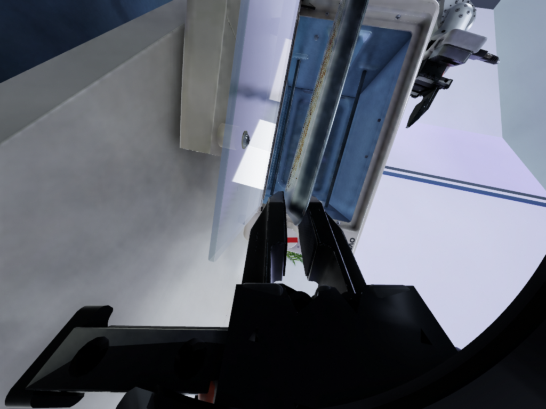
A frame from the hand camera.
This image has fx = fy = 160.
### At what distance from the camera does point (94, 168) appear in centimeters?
5.6

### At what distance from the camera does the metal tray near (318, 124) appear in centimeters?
7.3

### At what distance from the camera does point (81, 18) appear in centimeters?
56.2

